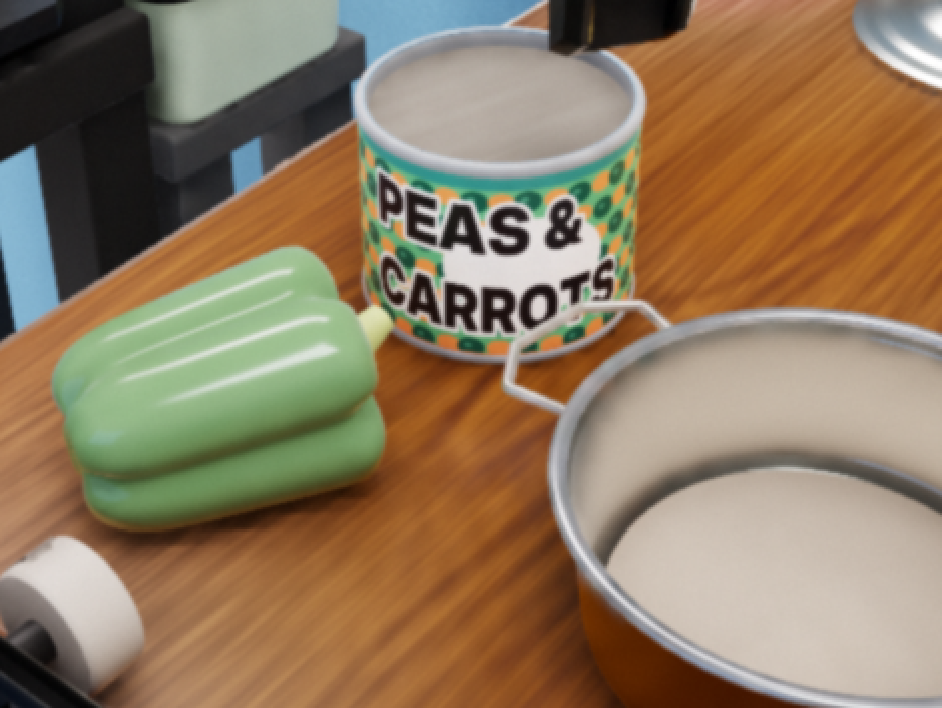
> check: width of the green pepper < 10 centimetres?
Yes
